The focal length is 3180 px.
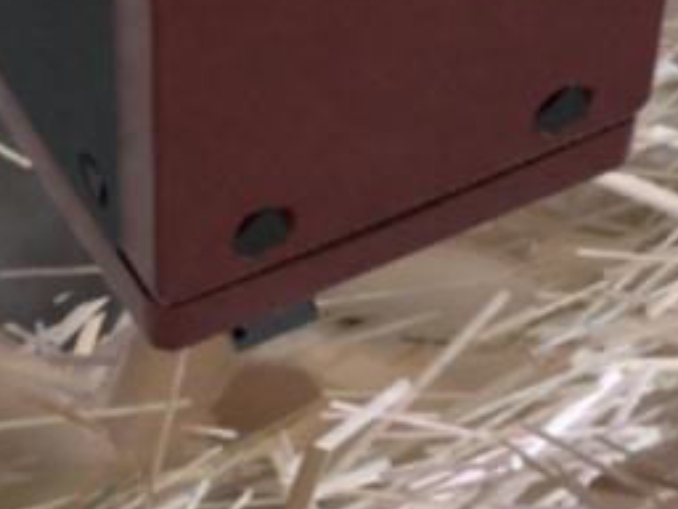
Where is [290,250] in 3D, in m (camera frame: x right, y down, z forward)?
(-0.004, 0.000, 0.232)

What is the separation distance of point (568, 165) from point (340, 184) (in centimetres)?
2.2

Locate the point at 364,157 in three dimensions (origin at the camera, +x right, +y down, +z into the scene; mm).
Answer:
(2, -7, 228)

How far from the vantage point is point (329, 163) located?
22.7 cm

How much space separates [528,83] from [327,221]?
0.018 metres

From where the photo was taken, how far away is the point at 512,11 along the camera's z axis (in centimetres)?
22.5

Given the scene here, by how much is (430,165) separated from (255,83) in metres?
0.022

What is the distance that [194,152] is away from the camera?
21.8cm

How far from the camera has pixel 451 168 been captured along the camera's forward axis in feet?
0.771

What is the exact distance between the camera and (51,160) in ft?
0.785

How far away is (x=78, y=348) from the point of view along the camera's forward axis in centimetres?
33.8

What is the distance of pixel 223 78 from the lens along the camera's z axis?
0.214 metres

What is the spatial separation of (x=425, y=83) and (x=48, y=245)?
0.105 m

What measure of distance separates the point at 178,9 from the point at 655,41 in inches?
1.81

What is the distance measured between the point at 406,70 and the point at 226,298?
2.2cm

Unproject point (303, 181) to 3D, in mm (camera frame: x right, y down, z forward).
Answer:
(-3, -5, 227)

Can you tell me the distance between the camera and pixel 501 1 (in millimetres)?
223

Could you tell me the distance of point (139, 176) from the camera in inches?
8.70
